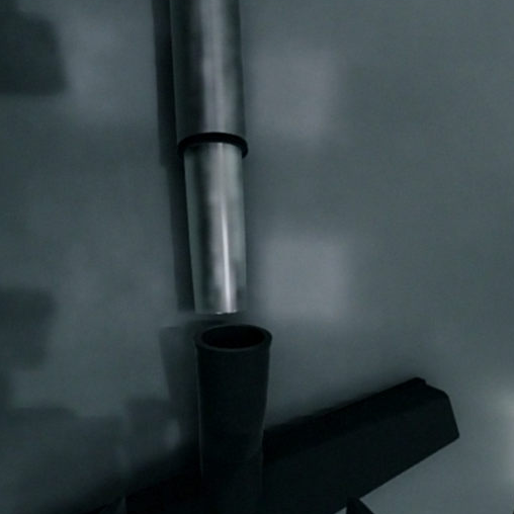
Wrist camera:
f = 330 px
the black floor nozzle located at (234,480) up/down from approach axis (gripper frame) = Down: 3.6 cm.
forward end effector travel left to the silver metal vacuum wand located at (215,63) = 10.0 cm.
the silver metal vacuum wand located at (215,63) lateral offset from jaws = Left: 1.1 cm.
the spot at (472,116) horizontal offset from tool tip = Right: 17.6 cm.
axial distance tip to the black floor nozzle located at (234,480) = 4.8 cm.
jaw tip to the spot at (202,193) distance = 14.0 cm.
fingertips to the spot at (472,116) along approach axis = 17.6 cm.
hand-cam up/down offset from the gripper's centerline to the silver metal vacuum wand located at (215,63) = Up: 17.3 cm.
